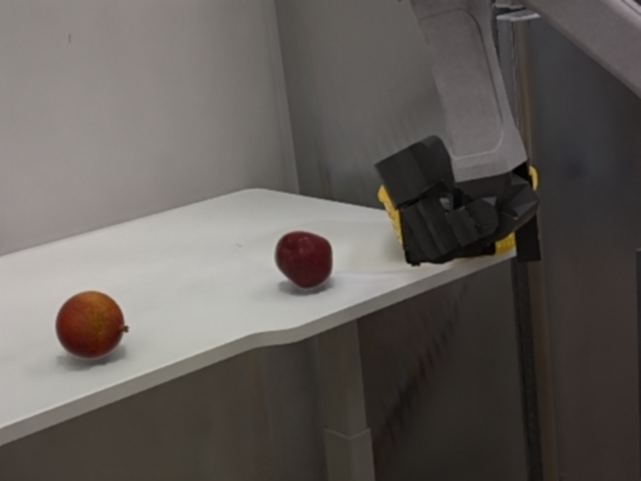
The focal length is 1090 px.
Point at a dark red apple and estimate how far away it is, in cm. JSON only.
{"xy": [297, 257], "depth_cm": 127.6}
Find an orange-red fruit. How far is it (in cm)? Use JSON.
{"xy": [92, 325], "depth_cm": 111.8}
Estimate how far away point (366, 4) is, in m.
1.661
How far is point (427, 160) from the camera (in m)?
1.071
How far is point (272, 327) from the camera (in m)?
1.197
